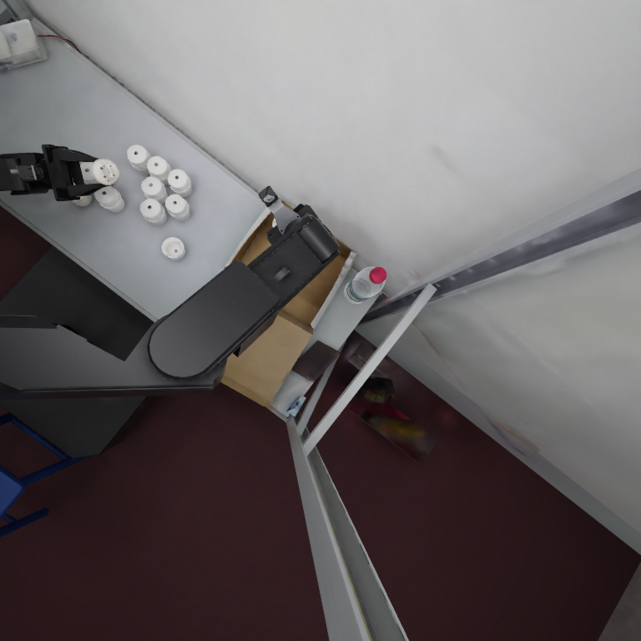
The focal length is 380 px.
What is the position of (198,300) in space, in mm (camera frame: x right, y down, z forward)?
(-148, -24, 455)

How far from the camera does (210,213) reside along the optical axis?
0.94 metres

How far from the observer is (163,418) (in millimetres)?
1584

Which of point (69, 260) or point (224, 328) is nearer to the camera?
point (224, 328)

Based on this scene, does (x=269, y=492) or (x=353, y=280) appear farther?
(x=269, y=492)

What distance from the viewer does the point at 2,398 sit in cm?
42.9

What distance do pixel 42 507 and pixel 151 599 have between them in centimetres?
57.3

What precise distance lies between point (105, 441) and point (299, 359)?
2.832 feet

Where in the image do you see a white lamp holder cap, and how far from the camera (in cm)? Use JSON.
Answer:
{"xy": [158, 210], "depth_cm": 86.8}

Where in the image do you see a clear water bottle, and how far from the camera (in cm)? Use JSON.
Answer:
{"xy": [356, 289], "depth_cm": 82.7}

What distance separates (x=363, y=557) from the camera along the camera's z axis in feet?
1.07

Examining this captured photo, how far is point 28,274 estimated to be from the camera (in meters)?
1.33

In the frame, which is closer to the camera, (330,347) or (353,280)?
(353,280)

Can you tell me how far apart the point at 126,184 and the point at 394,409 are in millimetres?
1154

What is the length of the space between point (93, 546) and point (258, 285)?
1.63m

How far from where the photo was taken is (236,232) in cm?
94.7

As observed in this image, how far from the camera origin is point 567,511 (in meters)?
1.77

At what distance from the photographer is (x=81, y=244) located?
899 millimetres

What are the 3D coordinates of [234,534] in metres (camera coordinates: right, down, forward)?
(-0.359, 0.899, 1.578)
